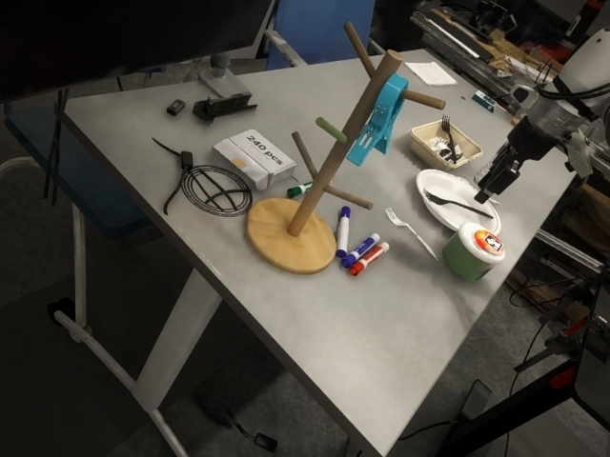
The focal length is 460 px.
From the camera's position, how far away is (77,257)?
112.9 centimetres

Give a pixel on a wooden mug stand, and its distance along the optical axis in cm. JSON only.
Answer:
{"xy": [284, 231], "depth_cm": 77.2}

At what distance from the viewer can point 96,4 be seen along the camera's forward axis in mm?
509

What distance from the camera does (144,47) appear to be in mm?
621

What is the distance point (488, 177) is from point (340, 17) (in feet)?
3.543

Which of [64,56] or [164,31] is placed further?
[164,31]

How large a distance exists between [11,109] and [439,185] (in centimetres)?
107.5

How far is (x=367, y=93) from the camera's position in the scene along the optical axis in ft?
1.951

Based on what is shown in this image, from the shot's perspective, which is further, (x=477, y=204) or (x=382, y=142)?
(x=477, y=204)

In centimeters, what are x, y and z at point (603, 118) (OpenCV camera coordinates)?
(48.2, -17.8, 74.0)

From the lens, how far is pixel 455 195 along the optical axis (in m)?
1.129

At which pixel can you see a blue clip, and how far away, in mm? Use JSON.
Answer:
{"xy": [394, 83], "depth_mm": 568}

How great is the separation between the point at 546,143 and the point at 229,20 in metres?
0.578

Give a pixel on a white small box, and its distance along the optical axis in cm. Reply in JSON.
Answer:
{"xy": [256, 149], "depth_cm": 86.6}

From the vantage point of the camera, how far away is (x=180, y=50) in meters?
0.693

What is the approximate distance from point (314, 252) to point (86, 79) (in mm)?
415

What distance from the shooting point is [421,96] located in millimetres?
555

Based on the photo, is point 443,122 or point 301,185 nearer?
point 301,185

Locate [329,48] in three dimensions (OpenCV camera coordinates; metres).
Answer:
(0.094, -0.696, 1.768)

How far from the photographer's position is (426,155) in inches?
45.86
